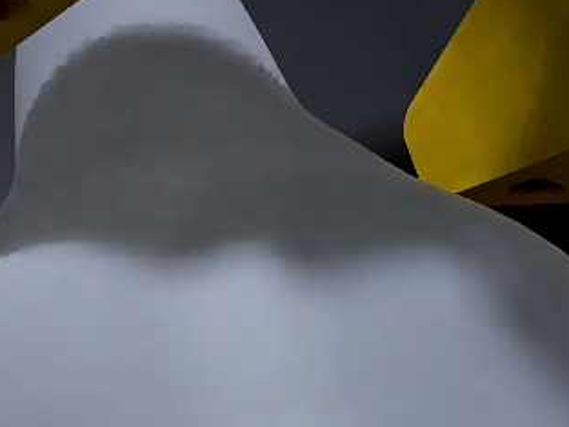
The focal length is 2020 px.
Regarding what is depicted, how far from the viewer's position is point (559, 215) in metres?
0.308

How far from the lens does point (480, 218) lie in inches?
7.37

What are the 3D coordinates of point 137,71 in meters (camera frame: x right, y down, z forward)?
(-0.016, -0.016, 0.222)

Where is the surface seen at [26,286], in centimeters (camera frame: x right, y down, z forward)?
(-2.3, 0.6, 17.7)

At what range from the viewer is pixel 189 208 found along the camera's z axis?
18.0 cm

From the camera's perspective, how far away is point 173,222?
17.8 cm

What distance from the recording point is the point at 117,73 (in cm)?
22.3

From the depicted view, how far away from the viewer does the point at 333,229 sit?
17.7 cm

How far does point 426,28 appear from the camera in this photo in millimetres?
334

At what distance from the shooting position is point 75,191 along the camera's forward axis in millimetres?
197

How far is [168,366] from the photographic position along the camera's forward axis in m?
0.166
